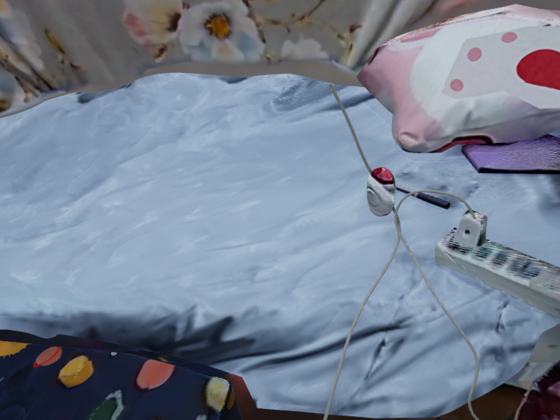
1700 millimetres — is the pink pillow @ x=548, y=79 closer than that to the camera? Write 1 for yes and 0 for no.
1
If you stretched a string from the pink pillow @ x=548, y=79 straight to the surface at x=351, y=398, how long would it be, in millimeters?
The distance is about 660 millimetres.
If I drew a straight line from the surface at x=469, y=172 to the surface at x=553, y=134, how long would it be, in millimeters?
They're about 207 millimetres apart.
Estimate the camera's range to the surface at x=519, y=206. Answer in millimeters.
That's 694 millimetres.
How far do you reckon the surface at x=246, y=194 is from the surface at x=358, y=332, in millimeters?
About 361 millimetres, straight-line.
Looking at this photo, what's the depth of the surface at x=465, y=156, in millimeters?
827 millimetres, roughly.
